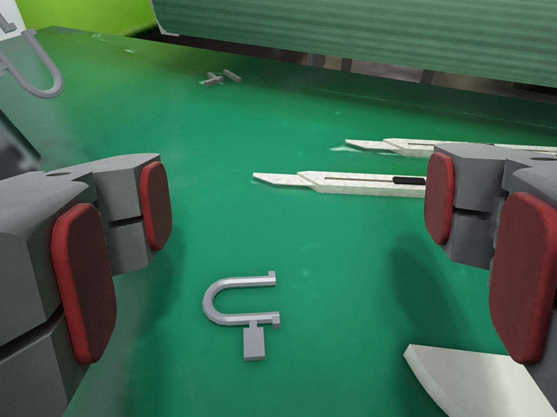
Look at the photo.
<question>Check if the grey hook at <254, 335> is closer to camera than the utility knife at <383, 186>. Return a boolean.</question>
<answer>true</answer>
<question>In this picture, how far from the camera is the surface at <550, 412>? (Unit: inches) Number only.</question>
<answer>4.5</answer>
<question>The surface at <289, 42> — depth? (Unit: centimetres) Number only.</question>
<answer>29.5</answer>
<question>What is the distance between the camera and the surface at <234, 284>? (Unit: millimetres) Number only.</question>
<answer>155</answer>
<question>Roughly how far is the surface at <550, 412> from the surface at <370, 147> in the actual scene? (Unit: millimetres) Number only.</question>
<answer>177</answer>
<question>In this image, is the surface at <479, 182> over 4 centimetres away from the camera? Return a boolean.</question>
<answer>true</answer>
